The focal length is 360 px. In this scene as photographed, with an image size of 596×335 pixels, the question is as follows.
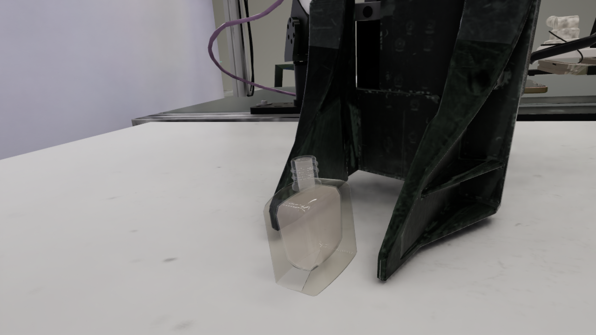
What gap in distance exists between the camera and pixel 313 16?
0.611ft

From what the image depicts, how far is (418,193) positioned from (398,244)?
0.020 meters

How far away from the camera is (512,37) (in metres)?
0.132

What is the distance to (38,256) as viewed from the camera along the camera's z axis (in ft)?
0.554

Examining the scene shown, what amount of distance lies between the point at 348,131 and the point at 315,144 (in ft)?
0.114

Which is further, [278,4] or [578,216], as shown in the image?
[278,4]

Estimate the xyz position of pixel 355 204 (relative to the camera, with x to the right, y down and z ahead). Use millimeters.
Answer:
(33, 21, 202)

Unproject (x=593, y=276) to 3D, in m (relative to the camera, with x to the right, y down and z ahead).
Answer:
(0.106, 0.039, 0.128)

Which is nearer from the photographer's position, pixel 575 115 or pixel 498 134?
pixel 498 134

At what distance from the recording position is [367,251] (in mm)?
153

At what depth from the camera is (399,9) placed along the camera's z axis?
171 mm

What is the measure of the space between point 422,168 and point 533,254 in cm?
6.0

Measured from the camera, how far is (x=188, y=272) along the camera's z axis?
0.483 feet

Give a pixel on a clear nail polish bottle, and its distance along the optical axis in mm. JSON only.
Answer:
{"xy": [321, 228], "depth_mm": 124}

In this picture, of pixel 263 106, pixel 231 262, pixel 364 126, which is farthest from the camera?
pixel 263 106

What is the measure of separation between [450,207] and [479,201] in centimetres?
1.5

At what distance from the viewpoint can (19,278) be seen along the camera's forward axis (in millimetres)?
151

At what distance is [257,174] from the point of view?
26.8 centimetres
